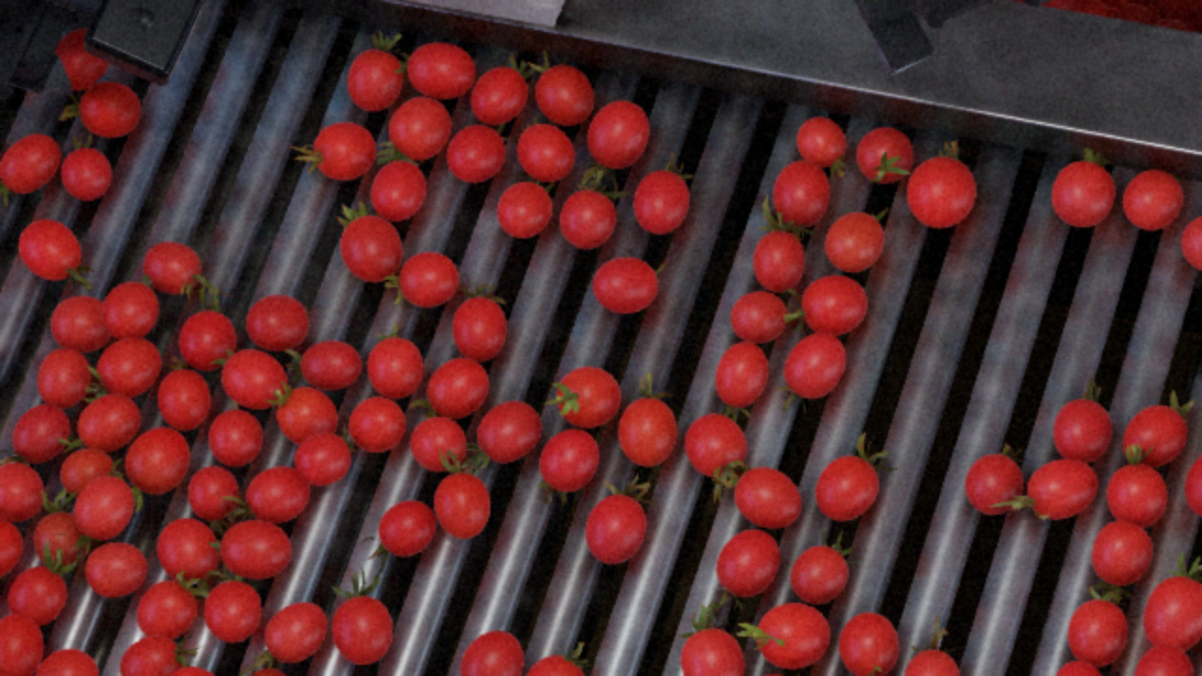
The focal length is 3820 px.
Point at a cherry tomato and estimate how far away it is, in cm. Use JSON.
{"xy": [34, 442], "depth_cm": 177.8}
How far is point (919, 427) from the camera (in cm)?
169.9
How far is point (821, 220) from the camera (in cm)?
175.7
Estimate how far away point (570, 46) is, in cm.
180.2
